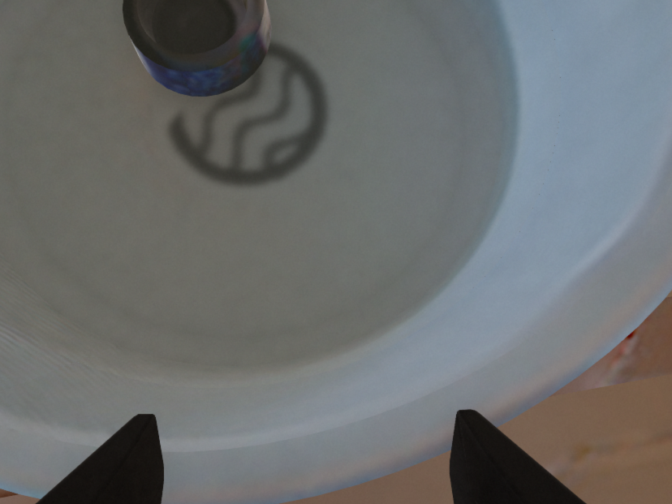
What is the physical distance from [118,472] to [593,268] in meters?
0.118

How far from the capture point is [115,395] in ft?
0.570

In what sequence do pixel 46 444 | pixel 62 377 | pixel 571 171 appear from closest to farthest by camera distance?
pixel 46 444
pixel 62 377
pixel 571 171

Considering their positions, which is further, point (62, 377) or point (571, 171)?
point (571, 171)

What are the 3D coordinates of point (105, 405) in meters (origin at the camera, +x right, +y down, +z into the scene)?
(-0.059, 0.039, 0.164)

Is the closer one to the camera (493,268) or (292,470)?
(292,470)

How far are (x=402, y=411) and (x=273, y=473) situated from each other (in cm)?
3.1

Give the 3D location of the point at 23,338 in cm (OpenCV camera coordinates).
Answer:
(-9.4, 2.6, 19.2)

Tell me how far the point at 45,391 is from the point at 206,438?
0.049 meters

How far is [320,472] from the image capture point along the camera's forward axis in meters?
0.139

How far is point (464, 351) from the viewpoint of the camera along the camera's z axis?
0.159 metres

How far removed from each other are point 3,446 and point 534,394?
117mm

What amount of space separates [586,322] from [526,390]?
0.021 metres

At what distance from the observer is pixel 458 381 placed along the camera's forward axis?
0.145 meters

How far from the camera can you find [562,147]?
21.1 cm

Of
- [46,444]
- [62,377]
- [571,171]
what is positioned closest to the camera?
[46,444]

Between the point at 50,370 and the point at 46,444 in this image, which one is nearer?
the point at 46,444

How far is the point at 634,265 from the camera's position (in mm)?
152

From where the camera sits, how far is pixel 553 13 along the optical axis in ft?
0.741

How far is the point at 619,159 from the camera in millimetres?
180

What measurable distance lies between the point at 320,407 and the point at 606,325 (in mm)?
68

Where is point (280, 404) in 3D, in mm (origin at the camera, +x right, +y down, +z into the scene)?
(-14, 39, 167)

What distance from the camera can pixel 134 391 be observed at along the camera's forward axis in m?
0.180
